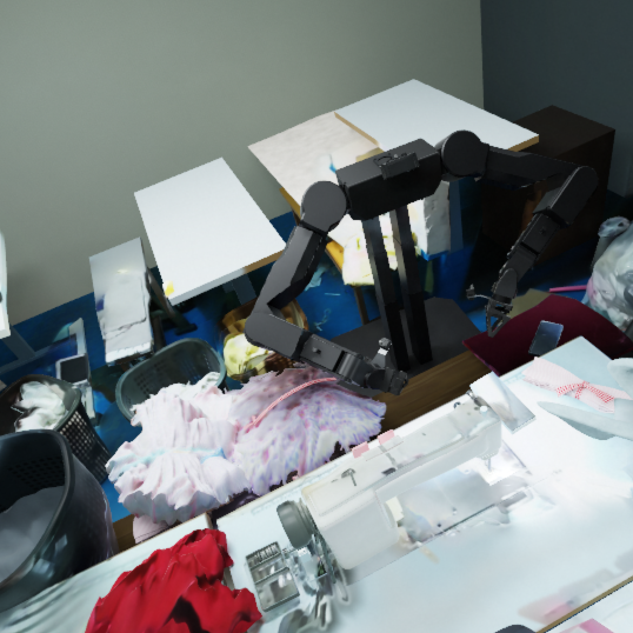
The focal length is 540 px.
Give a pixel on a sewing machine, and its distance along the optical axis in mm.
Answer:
(437, 498), 1143 mm

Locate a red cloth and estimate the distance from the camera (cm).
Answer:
[184,608], 101.9 cm

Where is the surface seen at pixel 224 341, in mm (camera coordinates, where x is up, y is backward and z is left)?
(-105, -2199, 373)

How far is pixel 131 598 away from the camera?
107.7 cm

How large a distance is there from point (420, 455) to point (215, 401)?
858 millimetres

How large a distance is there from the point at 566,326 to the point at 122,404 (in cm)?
162.7

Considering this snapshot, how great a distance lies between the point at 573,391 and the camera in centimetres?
123.4

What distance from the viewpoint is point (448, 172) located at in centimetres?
146.7

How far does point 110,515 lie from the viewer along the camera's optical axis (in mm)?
1451

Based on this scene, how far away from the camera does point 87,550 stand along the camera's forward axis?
1293 mm

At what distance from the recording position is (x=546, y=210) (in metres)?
1.51

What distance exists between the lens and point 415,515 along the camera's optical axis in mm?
1125

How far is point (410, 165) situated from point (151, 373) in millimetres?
1411

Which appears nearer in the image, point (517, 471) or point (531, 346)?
point (517, 471)

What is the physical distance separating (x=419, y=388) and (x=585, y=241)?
1570 millimetres

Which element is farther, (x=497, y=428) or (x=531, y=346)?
(x=531, y=346)

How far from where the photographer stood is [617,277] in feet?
6.78

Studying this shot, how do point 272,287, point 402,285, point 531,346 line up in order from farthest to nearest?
1. point 402,285
2. point 531,346
3. point 272,287

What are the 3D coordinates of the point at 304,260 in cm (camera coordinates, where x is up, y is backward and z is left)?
(14.5, -143.6, 3.1)
